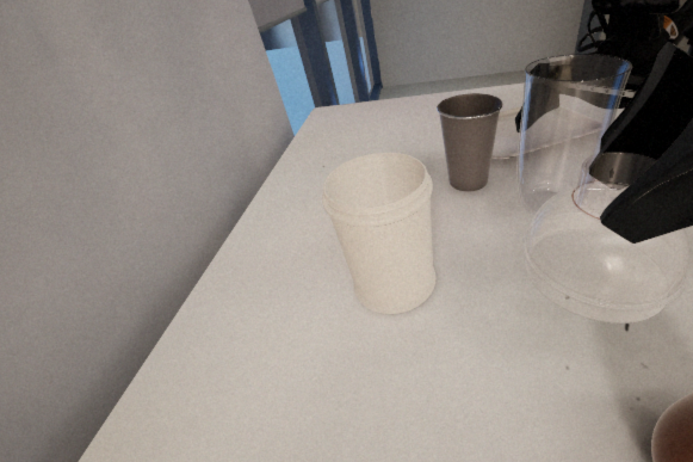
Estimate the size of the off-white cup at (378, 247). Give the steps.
Actual size ≈ 16.8 cm
Edge pixels: (376, 153), (380, 312)
Size in pixels = √((380 - 376)² + (312 - 153)²) = 159 px
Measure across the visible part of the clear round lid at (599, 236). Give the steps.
Actual size ≈ 8.3 cm
Edge pixels: (577, 180), (634, 322)
Size in pixels = √((634 - 577)² + (322 - 180)²) = 153 px
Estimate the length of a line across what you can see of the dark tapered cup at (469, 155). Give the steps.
Actual size ≈ 14.4 cm
Edge pixels: (469, 93), (469, 191)
Size in pixels = 191 - 93 = 98 px
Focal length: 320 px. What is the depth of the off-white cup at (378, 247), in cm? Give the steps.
Distance = focal length × actual size / size in pixels = 320 × 16.8 / 159 = 33.8 cm
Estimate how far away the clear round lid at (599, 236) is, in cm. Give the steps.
Distance = focal length × actual size / size in pixels = 320 × 8.3 / 153 = 17.4 cm
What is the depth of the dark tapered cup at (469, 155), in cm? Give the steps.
Distance = focal length × actual size / size in pixels = 320 × 14.4 / 98 = 47.0 cm
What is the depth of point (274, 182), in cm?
61.2
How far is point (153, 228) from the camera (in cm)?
42.6
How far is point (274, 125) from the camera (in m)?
0.781
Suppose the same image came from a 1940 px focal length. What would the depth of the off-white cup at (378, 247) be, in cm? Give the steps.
Distance = focal length × actual size / size in pixels = 1940 × 16.8 / 159 = 205.0 cm
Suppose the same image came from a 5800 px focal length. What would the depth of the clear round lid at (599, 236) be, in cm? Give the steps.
Distance = focal length × actual size / size in pixels = 5800 × 8.3 / 153 = 314.6 cm
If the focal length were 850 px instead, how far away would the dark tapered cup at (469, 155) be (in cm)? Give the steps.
Distance = focal length × actual size / size in pixels = 850 × 14.4 / 98 = 124.9 cm
